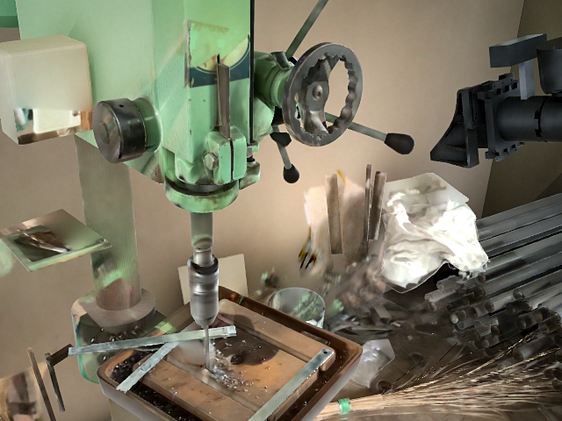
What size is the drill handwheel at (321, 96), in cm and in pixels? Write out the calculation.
Actual size ≈ 13.3 cm
Edge pixels: (305, 144), (339, 44)
Size in pixels = √((339 - 305)² + (144 - 44)²) = 106 px
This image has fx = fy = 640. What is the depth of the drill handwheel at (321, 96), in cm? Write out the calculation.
Depth = focal length × actual size / size in pixels = 640 × 13.3 / 106 = 80.3 cm
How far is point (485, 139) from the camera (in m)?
0.901
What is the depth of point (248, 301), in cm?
124.8
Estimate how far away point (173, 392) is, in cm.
102.5
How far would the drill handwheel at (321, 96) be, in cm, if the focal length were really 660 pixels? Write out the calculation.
Depth = focal length × actual size / size in pixels = 660 × 13.3 / 106 = 82.8 cm
